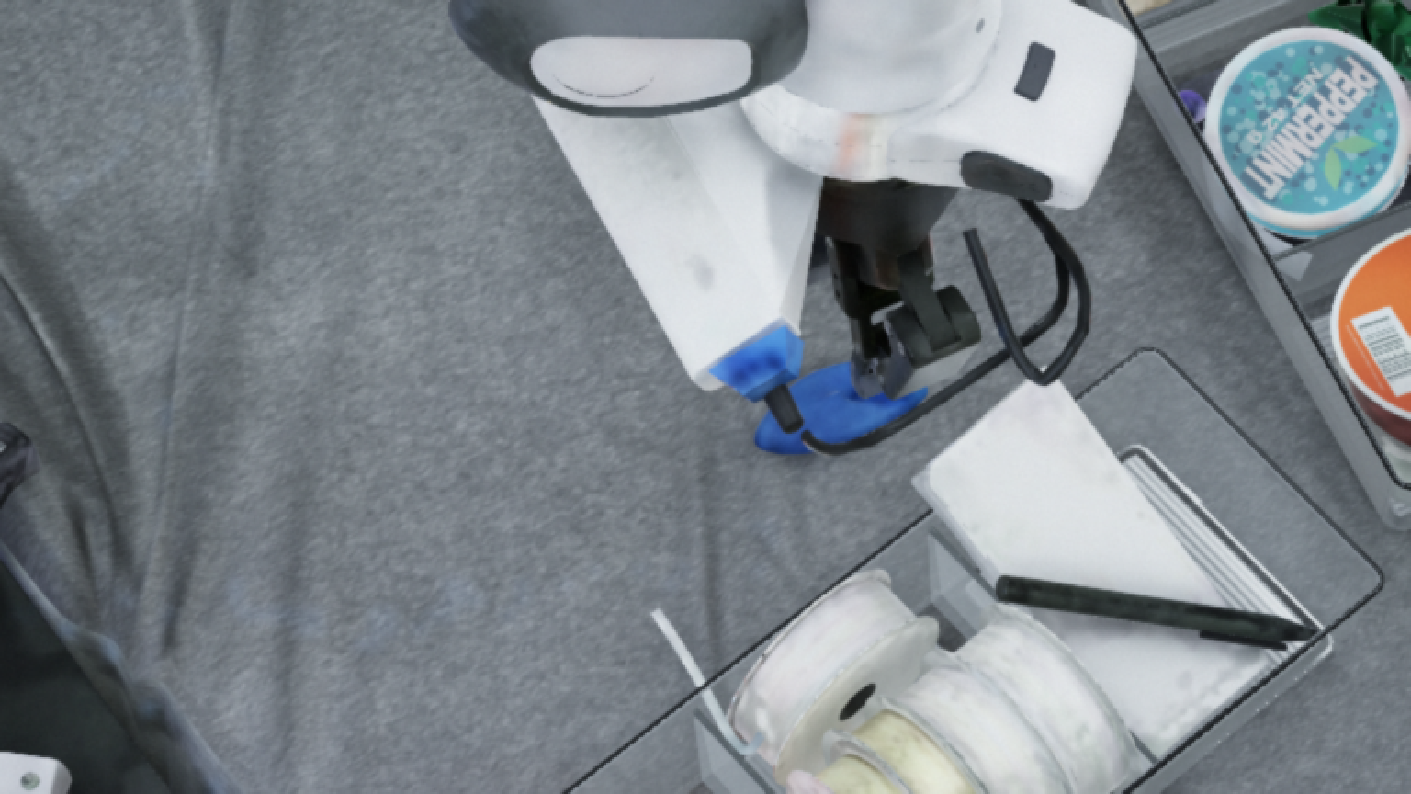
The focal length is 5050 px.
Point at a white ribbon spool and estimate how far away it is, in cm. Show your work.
Location: (987, 748)
Opposite edges: (911, 687), (1070, 785)
Span in pixels = √((1070 − 911)² + (785 − 687)²) = 187 px
Real span ≈ 6.7 cm
Depth = focal length × real span ÷ span in pixels = 5050 × 6.7 ÷ 187 = 180.9 cm
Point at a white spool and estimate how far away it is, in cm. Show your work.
Location: (1009, 644)
Opposite edges: (1029, 720), (1087, 670)
Span in pixels = √((1087 − 1029)² + (720 − 670)²) = 77 px
Real span ≈ 2.7 cm
Depth = focal length × real span ÷ span in pixels = 5050 × 2.7 ÷ 77 = 177.1 cm
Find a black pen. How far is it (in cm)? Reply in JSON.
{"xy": [1275, 629], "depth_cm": 183.7}
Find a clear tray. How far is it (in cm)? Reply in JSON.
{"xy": [1215, 456], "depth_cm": 185.3}
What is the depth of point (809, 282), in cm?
185.8
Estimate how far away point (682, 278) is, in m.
1.656
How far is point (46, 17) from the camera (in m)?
1.981
